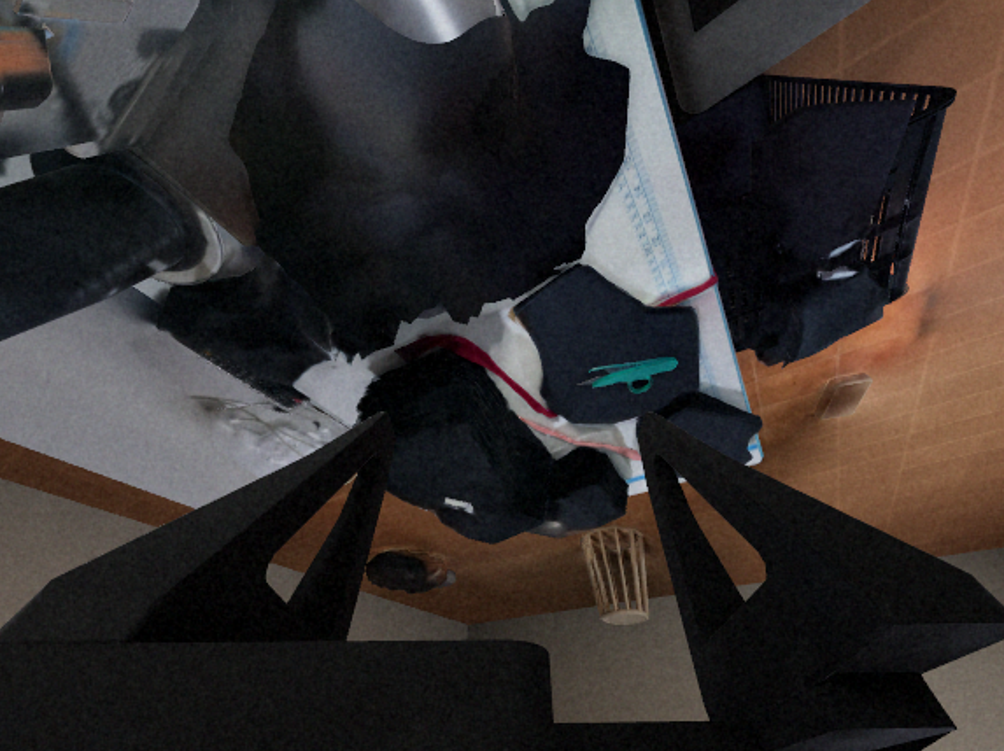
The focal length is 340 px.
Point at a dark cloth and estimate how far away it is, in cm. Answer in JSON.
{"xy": [794, 172], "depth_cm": 47.1}
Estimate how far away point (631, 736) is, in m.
0.069
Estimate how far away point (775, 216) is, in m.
0.527
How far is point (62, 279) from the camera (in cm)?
20.0
